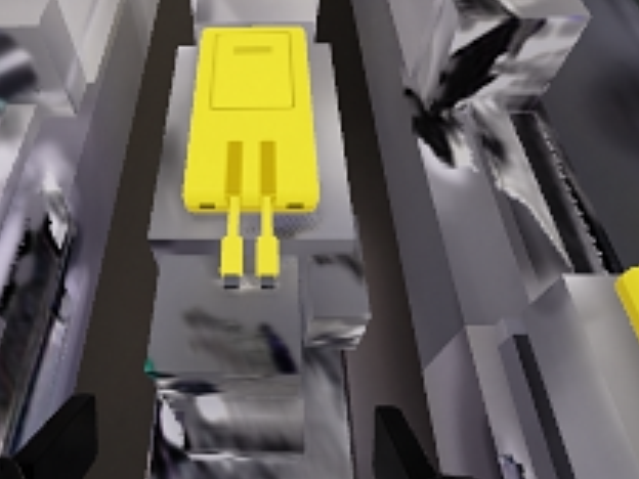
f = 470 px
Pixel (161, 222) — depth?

about 22.9 cm

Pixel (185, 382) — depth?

about 19.4 cm

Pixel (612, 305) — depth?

about 23.8 cm

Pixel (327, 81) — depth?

about 30.4 cm

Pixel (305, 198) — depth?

about 23.0 cm

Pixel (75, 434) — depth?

about 12.0 cm

